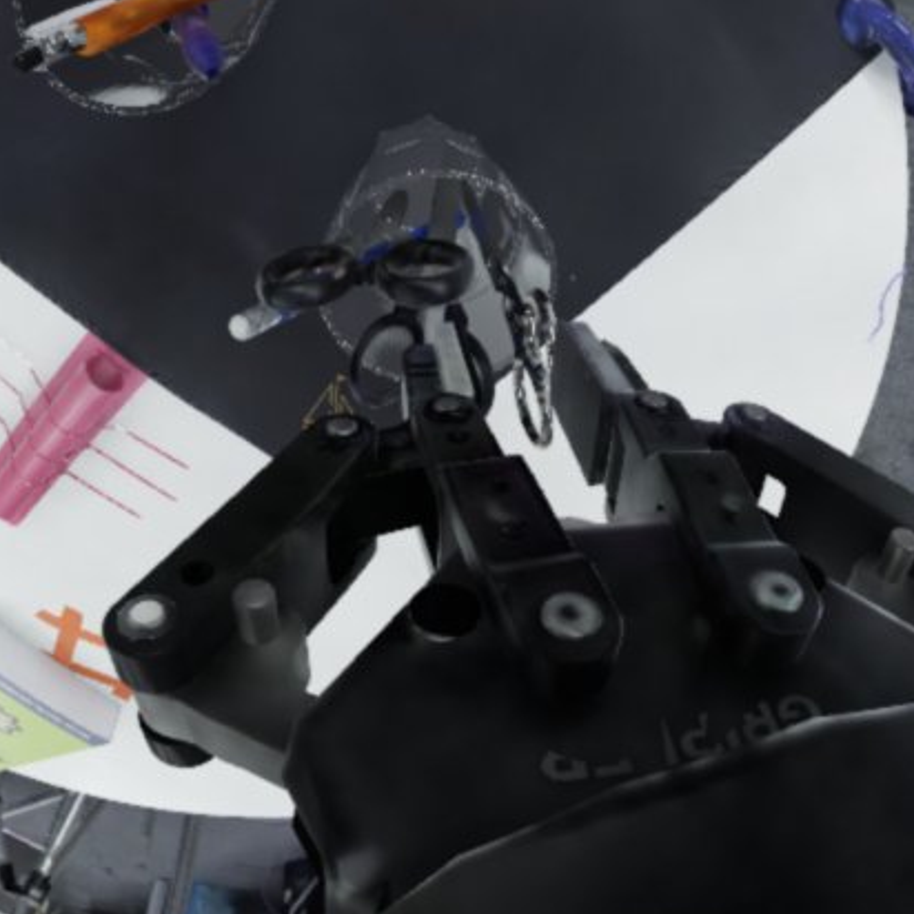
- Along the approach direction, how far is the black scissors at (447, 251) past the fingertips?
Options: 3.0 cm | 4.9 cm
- 4.9 cm
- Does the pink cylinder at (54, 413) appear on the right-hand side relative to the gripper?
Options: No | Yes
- No
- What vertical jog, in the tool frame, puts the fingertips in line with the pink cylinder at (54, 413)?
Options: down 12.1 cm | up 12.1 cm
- down 12.1 cm
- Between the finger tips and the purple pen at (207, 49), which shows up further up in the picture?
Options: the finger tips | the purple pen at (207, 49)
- the purple pen at (207, 49)
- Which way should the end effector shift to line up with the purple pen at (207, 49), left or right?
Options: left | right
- left
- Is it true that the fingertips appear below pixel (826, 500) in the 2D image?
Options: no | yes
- no
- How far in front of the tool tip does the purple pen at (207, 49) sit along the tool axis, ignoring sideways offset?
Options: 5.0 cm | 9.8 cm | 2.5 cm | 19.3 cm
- 5.0 cm
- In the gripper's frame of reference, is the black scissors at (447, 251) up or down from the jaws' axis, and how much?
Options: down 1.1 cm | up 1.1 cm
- up 1.1 cm
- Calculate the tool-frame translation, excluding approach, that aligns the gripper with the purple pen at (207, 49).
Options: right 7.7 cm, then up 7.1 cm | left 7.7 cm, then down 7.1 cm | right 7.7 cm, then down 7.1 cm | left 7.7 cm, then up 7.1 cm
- left 7.7 cm, then up 7.1 cm
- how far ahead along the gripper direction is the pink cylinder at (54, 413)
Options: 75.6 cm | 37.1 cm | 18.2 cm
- 18.2 cm
